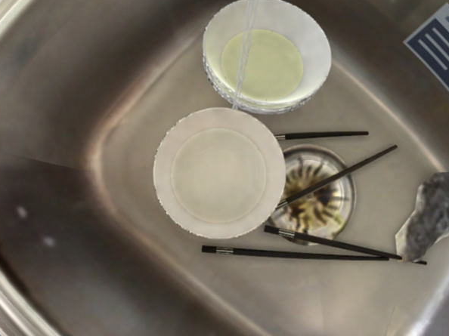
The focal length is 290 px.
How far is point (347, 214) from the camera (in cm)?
32.6
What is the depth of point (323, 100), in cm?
32.7
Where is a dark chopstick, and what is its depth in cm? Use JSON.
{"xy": [284, 255], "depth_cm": 31.7}
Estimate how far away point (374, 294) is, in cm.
33.1
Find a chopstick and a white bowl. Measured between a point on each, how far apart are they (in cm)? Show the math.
Chopstick: pixel (396, 257), depth ~ 32.4 cm
White bowl: pixel (221, 162), depth ~ 29.1 cm
Gap in the image plane ~ 24.5 cm
Depth gap = 32.4 - 29.1 = 3.3 cm
Distance = sqrt(gap in the image plane**2 + depth gap**2) = sqrt(24.5**2 + 3.3**2) = 24.7 cm
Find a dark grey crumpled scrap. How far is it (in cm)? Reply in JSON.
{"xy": [433, 196], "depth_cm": 31.1}
